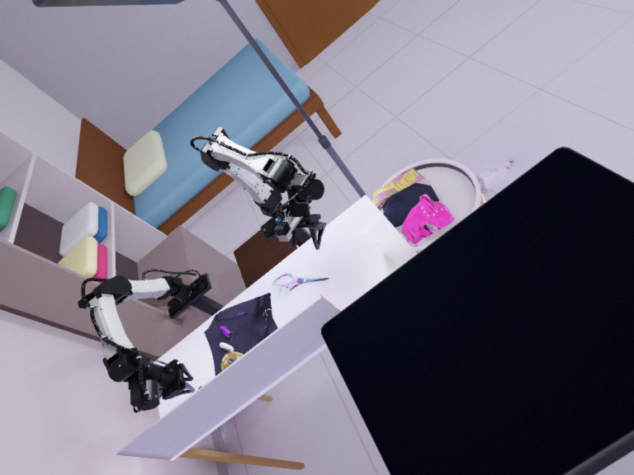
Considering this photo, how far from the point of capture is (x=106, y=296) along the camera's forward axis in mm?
1098

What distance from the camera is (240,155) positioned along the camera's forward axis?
107.3cm

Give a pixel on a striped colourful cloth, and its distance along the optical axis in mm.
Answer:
(402, 183), 1437 mm

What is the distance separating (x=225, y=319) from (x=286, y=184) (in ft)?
1.90

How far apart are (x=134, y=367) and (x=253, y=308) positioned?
40.9 centimetres

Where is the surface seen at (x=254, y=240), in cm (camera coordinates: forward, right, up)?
(199.9, -32.6, -1.5)

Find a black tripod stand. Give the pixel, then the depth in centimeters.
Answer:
(332, 154), 145.1 centimeters

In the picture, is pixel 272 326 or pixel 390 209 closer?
pixel 272 326

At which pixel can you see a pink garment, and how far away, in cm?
(427,217), 131.2 cm

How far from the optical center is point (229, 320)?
52.99 inches

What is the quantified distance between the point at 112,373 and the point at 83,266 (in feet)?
2.43

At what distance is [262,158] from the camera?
105.8cm

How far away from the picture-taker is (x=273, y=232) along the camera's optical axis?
1.45 metres

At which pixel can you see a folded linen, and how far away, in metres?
[103, 249], 1.726 metres

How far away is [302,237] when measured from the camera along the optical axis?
5.057 feet

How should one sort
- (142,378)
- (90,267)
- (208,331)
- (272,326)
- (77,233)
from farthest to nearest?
1. (77,233)
2. (90,267)
3. (208,331)
4. (272,326)
5. (142,378)

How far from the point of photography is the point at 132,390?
1027 mm

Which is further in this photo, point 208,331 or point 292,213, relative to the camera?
point 208,331

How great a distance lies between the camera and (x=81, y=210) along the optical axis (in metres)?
1.90

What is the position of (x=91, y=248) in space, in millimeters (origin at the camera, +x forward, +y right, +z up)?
(1660, -980, -48)

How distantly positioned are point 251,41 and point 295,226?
54.8cm
